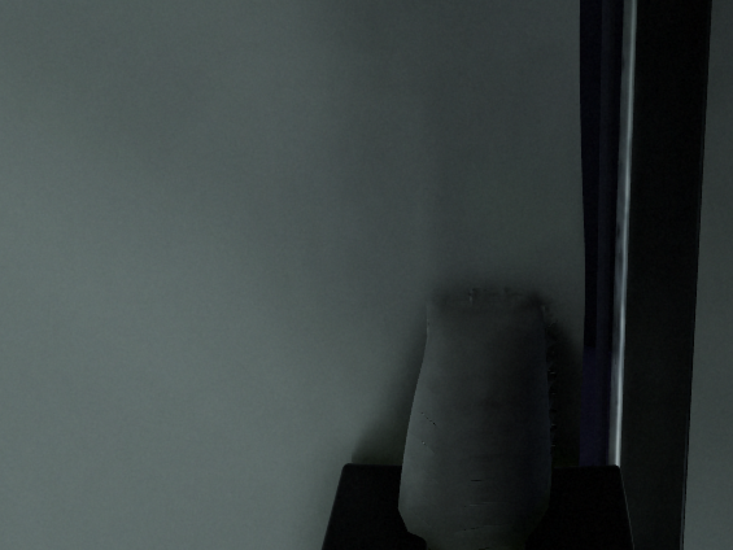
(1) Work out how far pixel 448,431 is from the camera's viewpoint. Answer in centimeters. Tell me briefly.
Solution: Close to 8 centimeters.
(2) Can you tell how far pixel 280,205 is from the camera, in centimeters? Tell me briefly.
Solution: It's about 9 centimeters away.
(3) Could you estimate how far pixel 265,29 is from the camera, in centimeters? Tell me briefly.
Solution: It's about 9 centimeters away.
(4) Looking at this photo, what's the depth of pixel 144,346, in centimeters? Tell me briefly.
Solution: Close to 10 centimeters.
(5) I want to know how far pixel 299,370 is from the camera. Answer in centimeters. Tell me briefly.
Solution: Looks like 10 centimeters.
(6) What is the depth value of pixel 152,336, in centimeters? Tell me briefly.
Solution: It's about 10 centimeters away.
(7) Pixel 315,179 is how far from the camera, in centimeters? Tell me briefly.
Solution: That's 9 centimeters.
